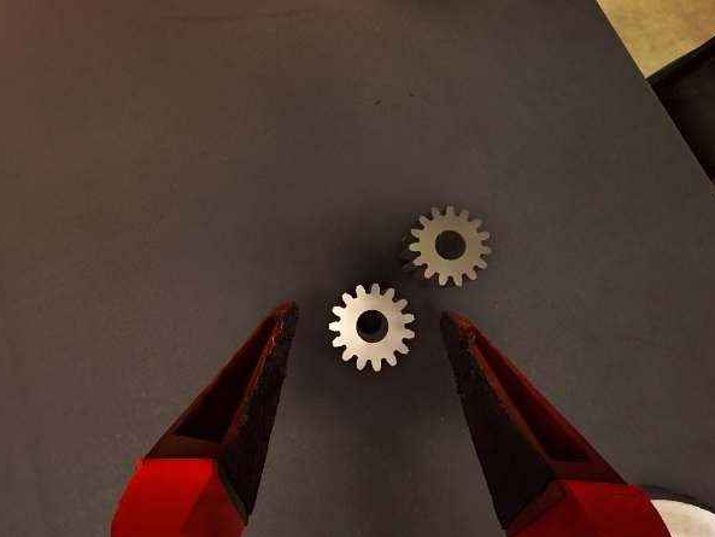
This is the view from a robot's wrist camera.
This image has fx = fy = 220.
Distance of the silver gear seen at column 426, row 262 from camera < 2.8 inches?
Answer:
no
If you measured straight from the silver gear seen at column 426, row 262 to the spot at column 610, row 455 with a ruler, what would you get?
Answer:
The distance separating the silver gear seen at column 426, row 262 and the spot at column 610, row 455 is roughly 5.9 inches.
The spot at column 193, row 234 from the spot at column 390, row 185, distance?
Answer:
The spot at column 390, row 185 lies at a distance from the spot at column 193, row 234 of about 5.0 inches.
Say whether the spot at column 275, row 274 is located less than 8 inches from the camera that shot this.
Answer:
yes
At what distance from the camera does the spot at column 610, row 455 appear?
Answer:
The distance from the camera to the spot at column 610, row 455 is 5.0 inches.
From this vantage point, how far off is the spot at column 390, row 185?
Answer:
The spot at column 390, row 185 has a depth from the camera of 5.7 inches.
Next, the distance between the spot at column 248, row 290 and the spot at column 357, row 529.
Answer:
The estimated distance from the spot at column 357, row 529 to the spot at column 248, row 290 is 5.7 inches.
